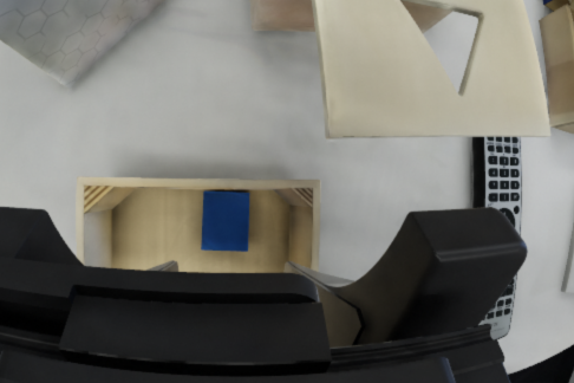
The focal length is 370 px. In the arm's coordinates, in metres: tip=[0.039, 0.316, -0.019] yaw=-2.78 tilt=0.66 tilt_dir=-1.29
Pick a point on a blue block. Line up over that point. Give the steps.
Blue block: at (229, 221)
Going straight down, the gripper lands at: (225, 246)
Error right in the image ≈ 0.003 m
Error up in the image ≈ 0.016 m
Image right, in the arm's axes = (cos(yaw), sin(yaw)) = (cos(-2.78), sin(-2.78)) = (-0.935, -0.354)
Image up, in the arm's axes = (-sin(yaw), cos(yaw)) = (0.354, -0.935)
Move = error right · image right + error up · image up = 0.003 · (-0.935, -0.354) + 0.016 · (0.354, -0.935) = (0.003, -0.016) m
New position = tip + move = (0.039, 0.316) + (0.003, -0.016) = (0.042, 0.300) m
Distance to move = √(0.003² + (-0.016)²) = 0.016 m
Lined up to begin with (within 0.02 m)? 0.016 < 0.02, so yes
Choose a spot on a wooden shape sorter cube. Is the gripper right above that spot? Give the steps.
Wooden shape sorter cube: at (359, 53)
Going straight down, the gripper lands at: (225, 246)
Error right in the image ≈ 0.046 m
Error up in the image ≈ 0.086 m
Image right, in the arm's axes = (cos(yaw), sin(yaw)) = (cos(-2.78), sin(-2.78)) = (-0.935, -0.354)
Image up, in the arm's axes = (-sin(yaw), cos(yaw)) = (0.354, -0.935)
Move = error right · image right + error up · image up = 0.046 · (-0.935, -0.354) + 0.086 · (0.354, -0.935) = (-0.013, -0.097) m
New position = tip + move = (0.039, 0.316) + (-0.013, -0.097) = (0.026, 0.219) m
Distance to move = √((-0.013)² + (-0.097)²) = 0.098 m
Lined up (within 0.02 m)? 0.098 ≥ 0.02, so no
